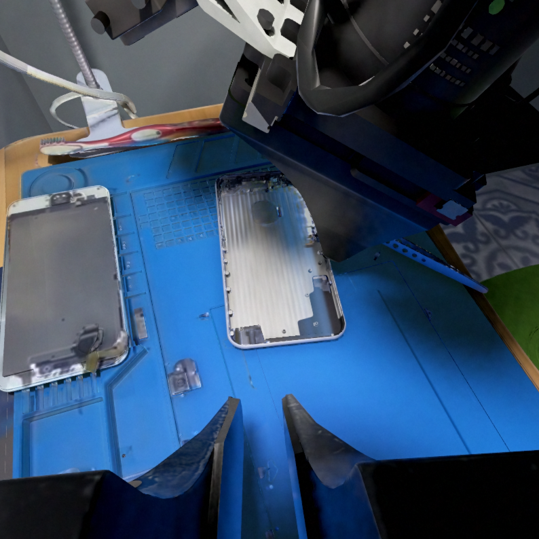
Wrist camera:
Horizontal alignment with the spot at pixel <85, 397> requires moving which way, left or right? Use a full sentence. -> To bring the tool in line with the spot at pixel <85, 397>, nudge it left.
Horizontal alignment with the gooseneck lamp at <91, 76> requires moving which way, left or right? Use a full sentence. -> To bring the tool in line with the gooseneck lamp at <91, 76>, nudge it left.
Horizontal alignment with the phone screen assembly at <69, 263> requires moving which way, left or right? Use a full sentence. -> To bring the tool in line with the phone screen assembly at <69, 263>, nudge it left.
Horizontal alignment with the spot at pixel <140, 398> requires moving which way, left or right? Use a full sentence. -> To bring the tool in line with the spot at pixel <140, 398>, nudge it left.
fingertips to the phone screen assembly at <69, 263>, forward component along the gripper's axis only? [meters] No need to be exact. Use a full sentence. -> The axial distance from the jaws to the phone screen assembly at <69, 263> is 0.12 m.
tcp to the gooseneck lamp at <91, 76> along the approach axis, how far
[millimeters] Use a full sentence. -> Ignoring sideways offset, the gooseneck lamp at <91, 76> is ahead of the fingertips along the gripper's pointing direction by 294 mm.
